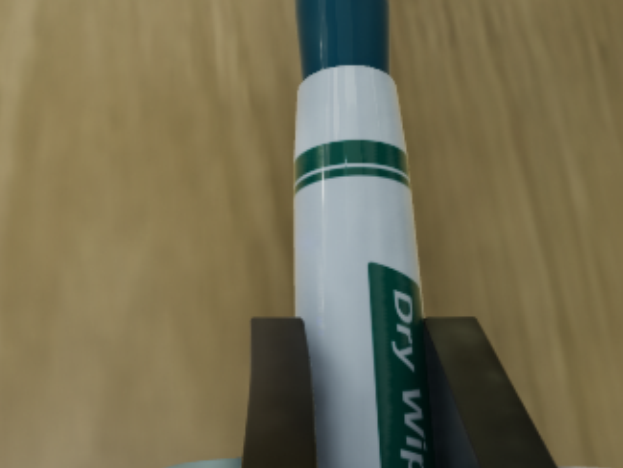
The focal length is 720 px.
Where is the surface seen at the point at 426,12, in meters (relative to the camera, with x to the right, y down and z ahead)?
(0.027, -0.052, 0.164)

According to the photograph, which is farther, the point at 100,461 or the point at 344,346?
the point at 100,461

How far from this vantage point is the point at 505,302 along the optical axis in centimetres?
15.2

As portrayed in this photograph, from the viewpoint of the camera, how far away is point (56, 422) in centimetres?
14.6

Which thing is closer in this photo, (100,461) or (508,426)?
(508,426)

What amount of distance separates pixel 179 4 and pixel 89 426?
0.096 m

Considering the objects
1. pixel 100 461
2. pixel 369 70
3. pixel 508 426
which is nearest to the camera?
pixel 508 426

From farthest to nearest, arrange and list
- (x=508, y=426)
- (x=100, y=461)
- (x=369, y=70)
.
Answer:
(x=100, y=461)
(x=369, y=70)
(x=508, y=426)

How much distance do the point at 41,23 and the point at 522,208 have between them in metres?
0.118

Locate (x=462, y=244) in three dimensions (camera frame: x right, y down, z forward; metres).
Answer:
(0.032, 0.002, 0.154)

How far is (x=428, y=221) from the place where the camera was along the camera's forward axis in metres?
0.155

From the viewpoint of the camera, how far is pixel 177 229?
6.07 inches

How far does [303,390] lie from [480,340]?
24 millimetres

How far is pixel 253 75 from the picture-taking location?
16.1 cm

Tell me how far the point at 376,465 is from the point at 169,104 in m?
0.100

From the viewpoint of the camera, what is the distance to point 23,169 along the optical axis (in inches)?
6.14

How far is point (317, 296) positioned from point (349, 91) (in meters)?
0.030

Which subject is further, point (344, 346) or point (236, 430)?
point (236, 430)

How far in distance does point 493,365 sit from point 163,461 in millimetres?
83

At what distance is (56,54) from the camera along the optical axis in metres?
0.161

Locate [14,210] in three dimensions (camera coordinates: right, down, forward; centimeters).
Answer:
(-6.6, -0.5, 15.4)

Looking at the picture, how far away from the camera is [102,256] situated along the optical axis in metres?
0.153

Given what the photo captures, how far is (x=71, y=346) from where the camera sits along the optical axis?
149mm
